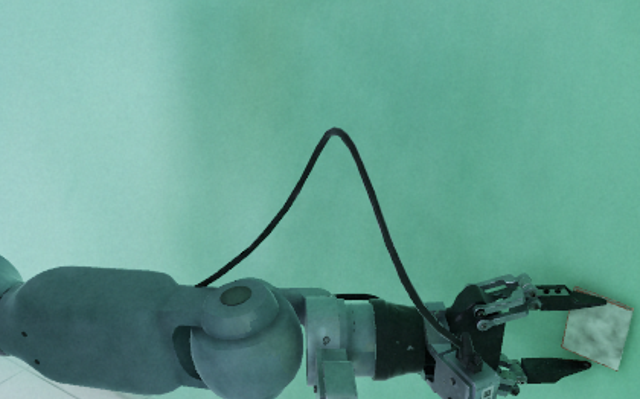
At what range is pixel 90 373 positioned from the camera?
614mm

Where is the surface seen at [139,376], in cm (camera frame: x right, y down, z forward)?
(-15.6, 15.3, 59.4)

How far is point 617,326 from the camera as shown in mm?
583

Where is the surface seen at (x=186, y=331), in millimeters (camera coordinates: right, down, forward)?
(-118, 116, 606)

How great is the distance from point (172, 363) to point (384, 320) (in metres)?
0.188

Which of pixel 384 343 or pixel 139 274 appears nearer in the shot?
pixel 384 343

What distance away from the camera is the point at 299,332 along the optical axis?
57.0cm

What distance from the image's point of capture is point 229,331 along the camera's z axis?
0.540 metres

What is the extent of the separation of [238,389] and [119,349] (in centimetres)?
11.4

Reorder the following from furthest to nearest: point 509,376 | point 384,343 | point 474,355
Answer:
point 509,376 → point 384,343 → point 474,355

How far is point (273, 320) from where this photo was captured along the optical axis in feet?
1.823

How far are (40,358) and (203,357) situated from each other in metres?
0.182

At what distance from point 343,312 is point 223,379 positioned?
0.110 m

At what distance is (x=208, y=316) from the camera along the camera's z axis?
55.0 cm

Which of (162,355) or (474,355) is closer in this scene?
(474,355)

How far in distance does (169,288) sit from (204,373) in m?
0.083

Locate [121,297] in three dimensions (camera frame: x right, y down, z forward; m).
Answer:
(-0.170, 0.084, 0.586)

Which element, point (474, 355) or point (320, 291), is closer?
point (474, 355)

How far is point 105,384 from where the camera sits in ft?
2.020

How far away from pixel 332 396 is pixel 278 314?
0.091 m

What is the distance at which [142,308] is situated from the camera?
571 millimetres

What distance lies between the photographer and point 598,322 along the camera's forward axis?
1.949 ft

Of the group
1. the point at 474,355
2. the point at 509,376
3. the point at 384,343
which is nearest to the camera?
the point at 474,355
